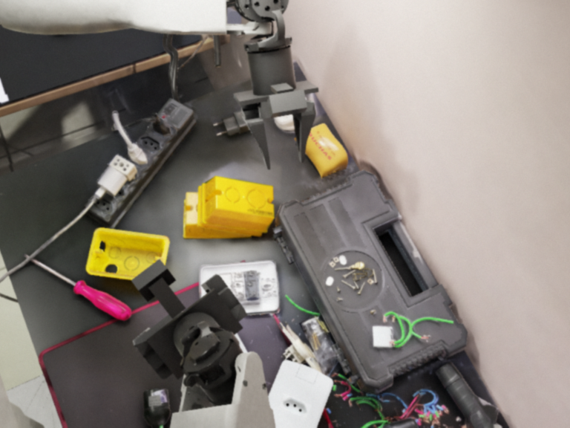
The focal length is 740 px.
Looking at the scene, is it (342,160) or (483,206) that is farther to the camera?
(342,160)

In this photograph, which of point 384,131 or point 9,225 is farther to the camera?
point 9,225

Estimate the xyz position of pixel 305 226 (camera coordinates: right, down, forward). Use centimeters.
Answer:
(3.1, 1.9, 112.8)

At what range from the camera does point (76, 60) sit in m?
1.318

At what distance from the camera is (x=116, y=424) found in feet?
3.460

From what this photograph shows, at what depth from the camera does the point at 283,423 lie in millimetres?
1014

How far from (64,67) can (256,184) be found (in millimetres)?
446

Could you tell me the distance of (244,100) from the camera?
929 mm

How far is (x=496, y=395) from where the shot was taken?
1.100m

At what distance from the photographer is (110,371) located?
1.084 metres

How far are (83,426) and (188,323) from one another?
0.302 metres

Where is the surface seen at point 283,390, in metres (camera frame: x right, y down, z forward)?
(-0.003, 0.246, 1.032)

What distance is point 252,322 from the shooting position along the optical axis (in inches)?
44.24

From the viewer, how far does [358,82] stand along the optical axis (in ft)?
3.649

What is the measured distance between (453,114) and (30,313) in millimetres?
686

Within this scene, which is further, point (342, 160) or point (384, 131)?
point (342, 160)

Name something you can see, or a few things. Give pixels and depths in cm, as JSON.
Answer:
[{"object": "black tool case", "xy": [348, 209], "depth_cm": 114.1}, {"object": "clear bag", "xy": [315, 336], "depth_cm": 111.4}, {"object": "empty yellow wall box", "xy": [136, 249], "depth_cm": 116.2}, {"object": "white cable", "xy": [77, 218], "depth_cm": 113.3}]

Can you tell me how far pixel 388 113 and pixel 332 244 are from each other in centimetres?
21.4
